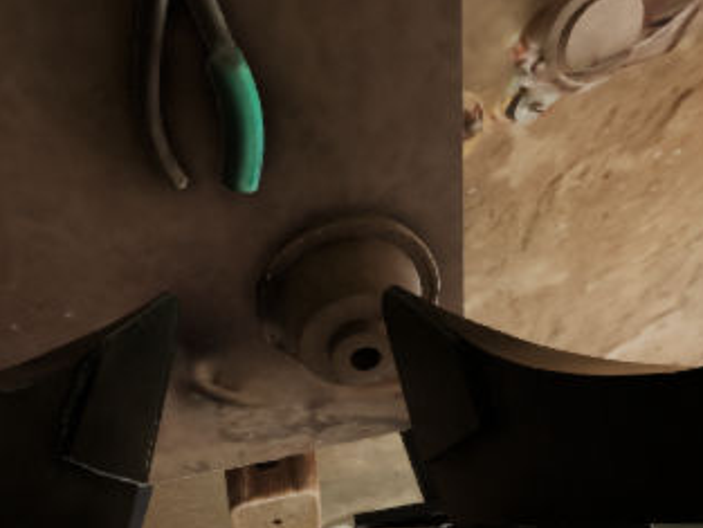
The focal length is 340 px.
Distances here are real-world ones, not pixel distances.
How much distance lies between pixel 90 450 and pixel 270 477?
1080 mm

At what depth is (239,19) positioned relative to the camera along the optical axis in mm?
142

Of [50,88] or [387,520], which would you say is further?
[387,520]

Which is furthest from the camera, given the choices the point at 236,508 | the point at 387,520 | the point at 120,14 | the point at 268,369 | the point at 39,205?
the point at 236,508

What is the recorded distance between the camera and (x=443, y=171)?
19.6cm

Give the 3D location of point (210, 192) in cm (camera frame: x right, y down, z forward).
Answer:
(-7.7, -3.8, 17.0)

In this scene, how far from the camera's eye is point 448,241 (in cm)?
21.8

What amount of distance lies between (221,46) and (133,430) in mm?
146

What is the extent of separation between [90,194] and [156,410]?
0.122 meters

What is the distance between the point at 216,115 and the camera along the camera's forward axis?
6.11 inches

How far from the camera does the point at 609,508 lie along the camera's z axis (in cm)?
5.5

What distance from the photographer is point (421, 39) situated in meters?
0.164

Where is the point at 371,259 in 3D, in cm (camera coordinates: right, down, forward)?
(0.7, -0.2, 18.4)

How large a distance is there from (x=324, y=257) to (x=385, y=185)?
0.050m

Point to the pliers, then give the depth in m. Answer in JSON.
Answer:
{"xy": [212, 25], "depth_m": 0.132}

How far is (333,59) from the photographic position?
15.8cm

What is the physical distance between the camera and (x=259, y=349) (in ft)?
0.743

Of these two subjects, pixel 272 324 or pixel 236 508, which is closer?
pixel 272 324
